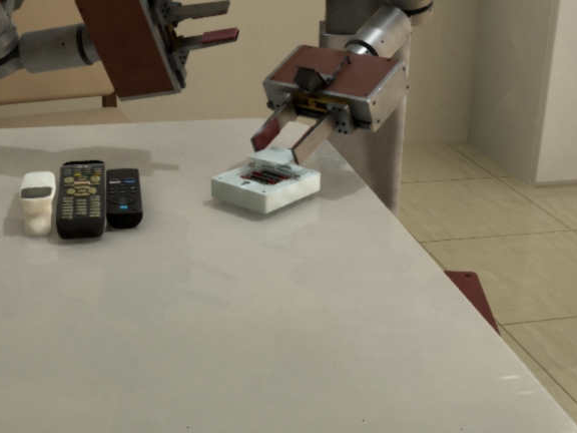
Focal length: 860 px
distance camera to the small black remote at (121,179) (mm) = 973
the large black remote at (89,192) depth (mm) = 924
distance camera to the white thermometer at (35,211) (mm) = 868
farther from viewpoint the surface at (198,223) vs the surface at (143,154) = surface at (143,154)
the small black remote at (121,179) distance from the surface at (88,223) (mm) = 127
